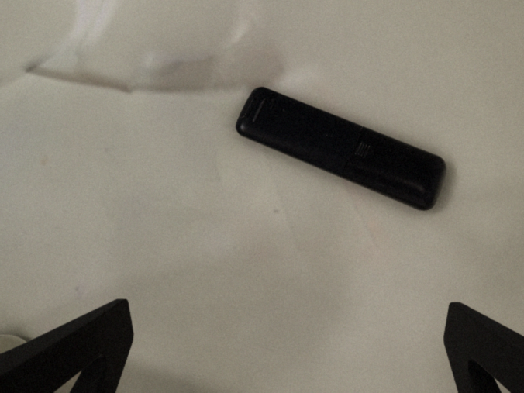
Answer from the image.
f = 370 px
The black remote control seen at [324, 142] appears at a camera distance of twenty-four centimetres.
From the end effector fingertips to the black battery cover seen at [364, 165] it is fourteen centimetres.
In this image, the black remote control seen at [324, 142] sits on the gripper's right.
The end effector reaches point [332, 162] with its fingertips after moving two centimetres right, zero centimetres up and fourteen centimetres forward.
The left-right offset of point [354, 178] with respect to the end effector is four centimetres right.
